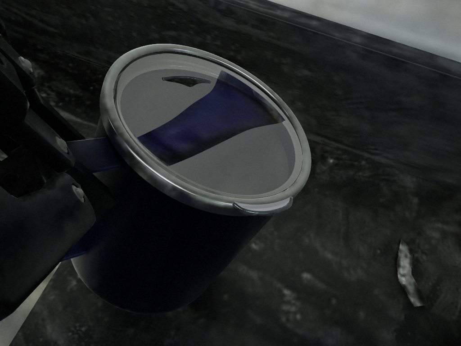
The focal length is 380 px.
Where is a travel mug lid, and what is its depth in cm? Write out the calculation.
Pixel: (201, 138)
Endpoints: (107, 73), (301, 189)
Size in the image = sqrt((301 - 107)^2 + (189 - 73)^2) = 226 px
True size ≈ 8.6 cm
Distance from the camera = focal length * true size / size in the image = 380 * 8.6 / 226 = 14.5 cm
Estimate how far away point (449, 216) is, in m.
0.315
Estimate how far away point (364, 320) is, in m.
0.257
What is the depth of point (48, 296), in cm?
23.8
